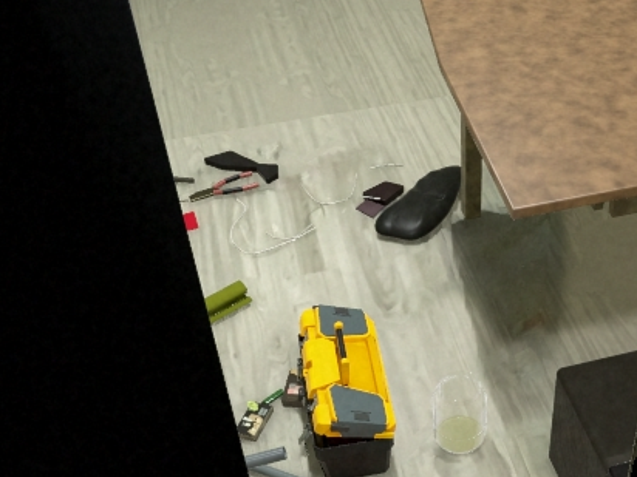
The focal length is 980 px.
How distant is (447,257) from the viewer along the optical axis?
8.901 ft

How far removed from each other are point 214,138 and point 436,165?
724mm

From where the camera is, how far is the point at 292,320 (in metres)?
2.580

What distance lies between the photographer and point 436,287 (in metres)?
2.620

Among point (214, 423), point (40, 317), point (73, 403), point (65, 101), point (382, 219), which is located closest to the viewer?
point (65, 101)

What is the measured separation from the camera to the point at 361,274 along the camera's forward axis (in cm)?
269.3

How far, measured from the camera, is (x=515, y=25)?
2.204 metres

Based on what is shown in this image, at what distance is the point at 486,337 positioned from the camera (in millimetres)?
2459

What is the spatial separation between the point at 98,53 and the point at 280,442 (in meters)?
1.669

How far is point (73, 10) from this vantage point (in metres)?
0.695

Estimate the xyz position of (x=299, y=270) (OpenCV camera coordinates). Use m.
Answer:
(-0.048, 0.091, 2.727)

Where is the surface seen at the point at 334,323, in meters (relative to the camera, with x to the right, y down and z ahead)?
(0.038, 0.193, 2.244)

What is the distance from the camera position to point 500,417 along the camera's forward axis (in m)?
2.251

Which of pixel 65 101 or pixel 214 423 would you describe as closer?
pixel 65 101

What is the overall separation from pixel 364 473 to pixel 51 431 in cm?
132.5

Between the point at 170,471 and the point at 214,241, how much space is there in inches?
73.54

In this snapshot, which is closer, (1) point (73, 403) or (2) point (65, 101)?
(2) point (65, 101)

